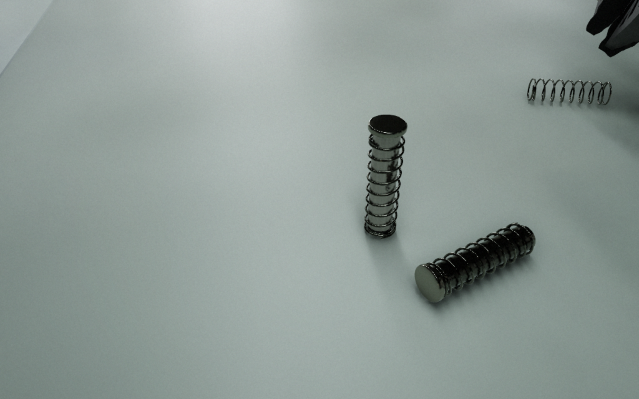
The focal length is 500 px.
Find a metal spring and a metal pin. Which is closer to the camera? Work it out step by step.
Metal spring: pixel (388, 235), depth ≈ 23.9 cm
Metal pin: pixel (427, 287), depth ≈ 20.5 cm
Compare the depths: 20.5 < 23.9
Closer to the camera: metal pin
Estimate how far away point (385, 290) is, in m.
0.214
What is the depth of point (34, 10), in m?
0.519
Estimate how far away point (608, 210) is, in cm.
25.4
